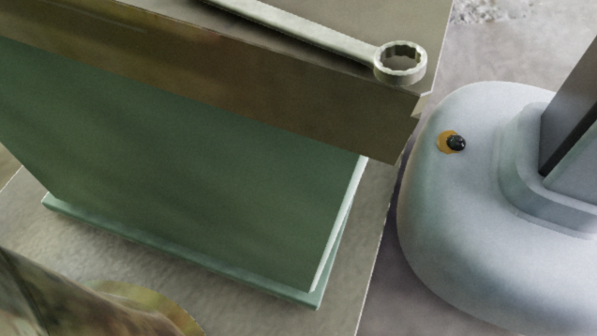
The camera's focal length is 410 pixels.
**distance camera the silver combination wrench located at (234, 6)
Options: 0.53 metres | 0.25 metres | 0.12 metres | 0.05 metres**
0.25 metres

**If I'm looking through this camera, how far away is the spot at pixel (576, 68)?
Options: 0.19 metres | 0.10 metres | 0.71 metres | 0.37 metres**
0.71 metres

**Estimate the true distance between the silver combination wrench located at (234, 6) and the spot at pixel (524, 267).
Options: 0.73 metres | 1.21 metres**
0.73 metres

**If I'm looking through this camera, how far away is the spot at pixel (134, 291)?
Options: 0.71 metres | 0.47 metres**
0.71 metres

